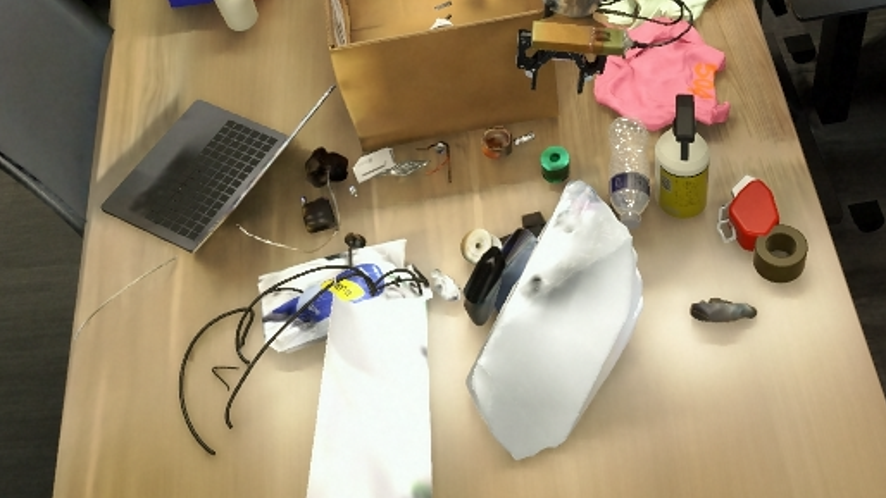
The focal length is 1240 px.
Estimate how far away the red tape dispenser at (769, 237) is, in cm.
192.2
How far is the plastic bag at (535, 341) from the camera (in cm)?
175.7
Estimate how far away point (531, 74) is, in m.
1.949
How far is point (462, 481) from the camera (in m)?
1.791
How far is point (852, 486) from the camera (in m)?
1.724
